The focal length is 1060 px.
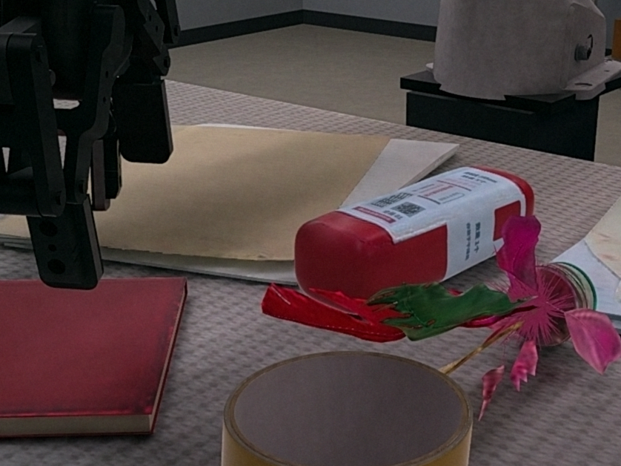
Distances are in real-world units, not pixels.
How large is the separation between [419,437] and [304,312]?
68mm

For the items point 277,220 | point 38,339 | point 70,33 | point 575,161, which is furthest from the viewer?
point 575,161

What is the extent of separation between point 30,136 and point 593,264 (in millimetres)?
360

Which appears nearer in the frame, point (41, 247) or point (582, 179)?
point (41, 247)

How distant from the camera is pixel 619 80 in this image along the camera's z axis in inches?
41.25

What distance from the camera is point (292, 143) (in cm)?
81.9

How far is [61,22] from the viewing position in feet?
1.124

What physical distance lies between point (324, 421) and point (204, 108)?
61.3 cm

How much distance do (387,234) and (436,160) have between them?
0.255 meters

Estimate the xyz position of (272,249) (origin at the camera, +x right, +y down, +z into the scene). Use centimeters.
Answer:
(-2.2, 1.0, 60.7)

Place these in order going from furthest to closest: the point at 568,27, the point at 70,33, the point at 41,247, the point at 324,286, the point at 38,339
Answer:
the point at 568,27
the point at 324,286
the point at 38,339
the point at 41,247
the point at 70,33

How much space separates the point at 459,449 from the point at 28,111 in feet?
0.559

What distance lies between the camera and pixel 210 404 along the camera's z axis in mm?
464

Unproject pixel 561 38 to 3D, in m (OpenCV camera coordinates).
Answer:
(0.233, -0.181, 0.970)

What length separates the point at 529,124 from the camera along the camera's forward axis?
0.958m

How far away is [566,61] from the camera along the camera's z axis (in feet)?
3.203

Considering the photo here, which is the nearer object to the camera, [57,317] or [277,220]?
[57,317]

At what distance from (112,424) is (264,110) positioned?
0.565m

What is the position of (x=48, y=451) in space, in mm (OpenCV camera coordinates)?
(-106, 88, 431)

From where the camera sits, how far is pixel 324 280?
1.771ft

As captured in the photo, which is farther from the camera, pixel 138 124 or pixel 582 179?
pixel 582 179

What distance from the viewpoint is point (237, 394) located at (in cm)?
36.5

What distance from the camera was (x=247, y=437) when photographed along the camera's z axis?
1.242 ft
